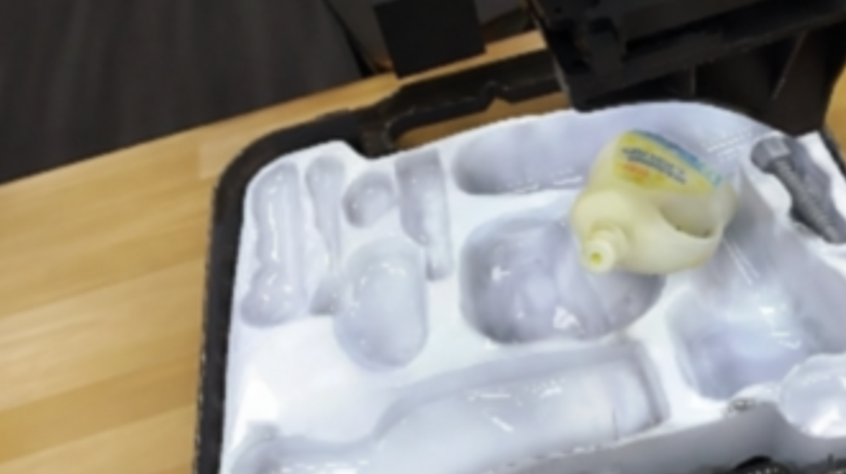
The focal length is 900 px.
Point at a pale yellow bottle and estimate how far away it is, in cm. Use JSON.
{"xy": [621, 216], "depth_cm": 33.9}
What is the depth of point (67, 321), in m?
0.45
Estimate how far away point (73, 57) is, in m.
1.77
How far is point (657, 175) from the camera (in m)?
0.36
